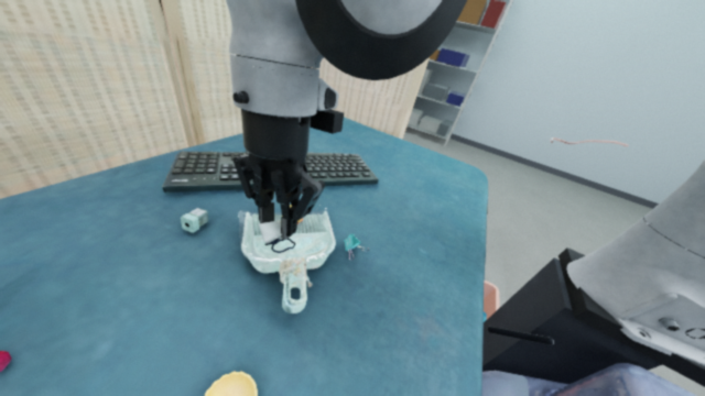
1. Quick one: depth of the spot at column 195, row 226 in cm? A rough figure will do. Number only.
36
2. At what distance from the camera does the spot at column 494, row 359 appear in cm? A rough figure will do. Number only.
53
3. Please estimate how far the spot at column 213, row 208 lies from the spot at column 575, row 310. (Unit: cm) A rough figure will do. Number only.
65
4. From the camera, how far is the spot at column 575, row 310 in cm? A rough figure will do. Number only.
39
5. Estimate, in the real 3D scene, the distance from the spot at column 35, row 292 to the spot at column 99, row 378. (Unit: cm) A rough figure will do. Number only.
14
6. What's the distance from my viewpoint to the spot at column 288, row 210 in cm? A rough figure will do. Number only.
30
